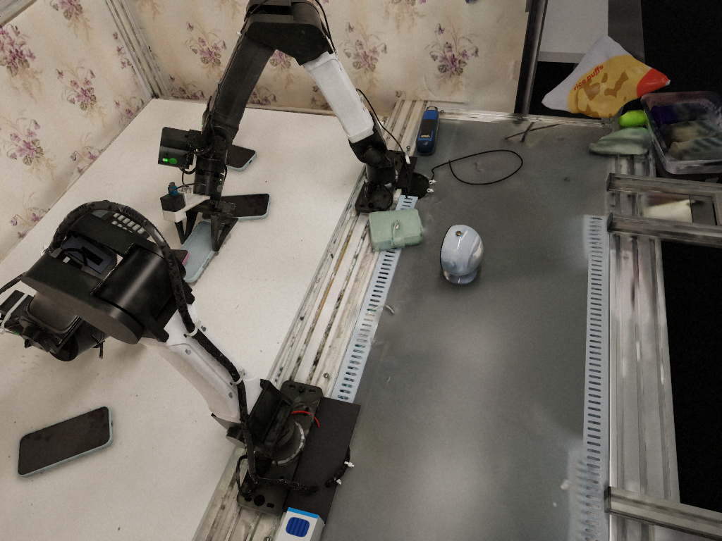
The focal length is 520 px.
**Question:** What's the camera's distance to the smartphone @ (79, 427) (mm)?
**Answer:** 850

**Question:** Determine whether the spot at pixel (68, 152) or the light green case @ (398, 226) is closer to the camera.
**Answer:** light green case @ (398, 226)

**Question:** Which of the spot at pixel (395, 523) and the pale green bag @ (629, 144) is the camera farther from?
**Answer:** pale green bag @ (629, 144)

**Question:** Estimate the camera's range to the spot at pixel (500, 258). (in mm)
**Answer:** 990

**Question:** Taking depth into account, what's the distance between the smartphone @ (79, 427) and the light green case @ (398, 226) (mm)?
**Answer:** 663

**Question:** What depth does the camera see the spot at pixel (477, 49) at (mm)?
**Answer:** 1192

